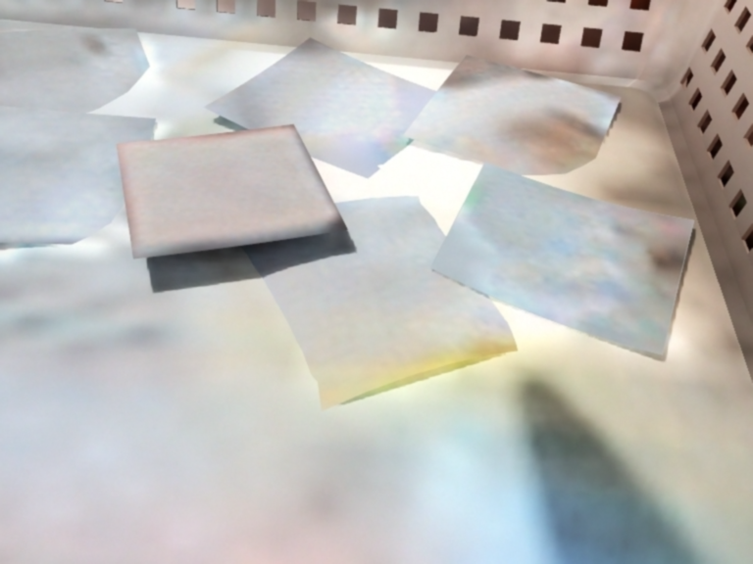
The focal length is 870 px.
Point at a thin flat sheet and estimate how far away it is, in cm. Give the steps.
Position in the image: (515, 113)
Edge pixels: (432, 96), (601, 144)
Size in pixels = sqrt((601 - 432)**2 + (144 - 96)**2) = 176 px
True size ~ 4.7 cm
Depth = focal length * true size / size in pixels = 870 * 4.7 / 176 = 23.2 cm
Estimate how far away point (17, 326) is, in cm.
16.6
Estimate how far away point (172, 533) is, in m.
0.134
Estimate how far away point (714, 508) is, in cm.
14.3
